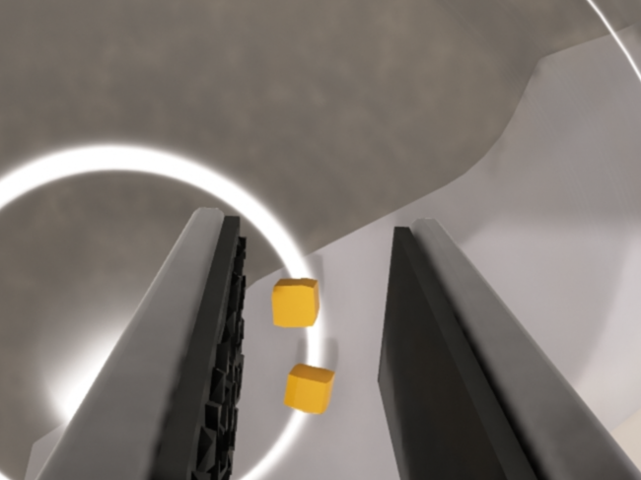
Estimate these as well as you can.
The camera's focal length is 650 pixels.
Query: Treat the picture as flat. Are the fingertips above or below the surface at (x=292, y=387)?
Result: Above.
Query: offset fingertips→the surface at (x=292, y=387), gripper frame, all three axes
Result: Left: 0.1 inches; down: 0.9 inches; forward: 0.5 inches.
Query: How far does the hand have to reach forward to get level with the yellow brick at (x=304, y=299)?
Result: Approximately 0.7 inches.
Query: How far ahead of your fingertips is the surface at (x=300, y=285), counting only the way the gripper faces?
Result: Approximately 0.7 inches.
